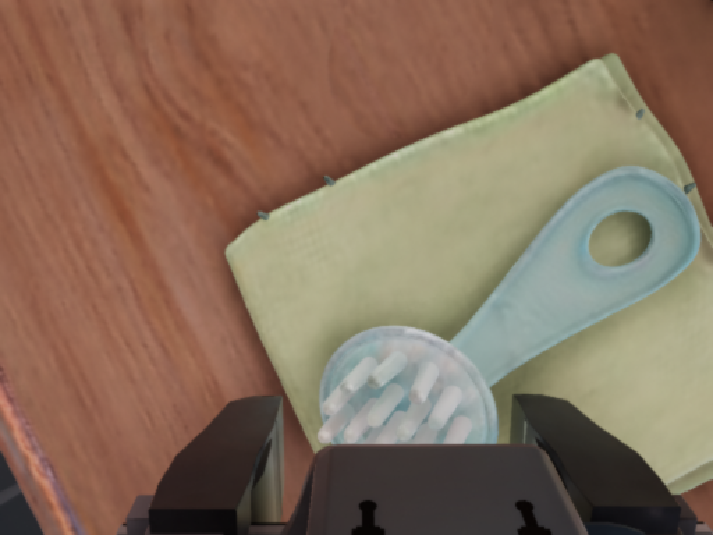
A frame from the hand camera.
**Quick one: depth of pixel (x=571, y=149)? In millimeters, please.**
158

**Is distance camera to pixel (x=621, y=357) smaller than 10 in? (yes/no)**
yes

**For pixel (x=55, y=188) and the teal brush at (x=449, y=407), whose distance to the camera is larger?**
pixel (x=55, y=188)

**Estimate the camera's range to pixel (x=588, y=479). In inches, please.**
4.4

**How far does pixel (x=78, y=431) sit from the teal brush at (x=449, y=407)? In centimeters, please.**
10.4

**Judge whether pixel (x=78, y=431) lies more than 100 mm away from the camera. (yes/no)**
yes

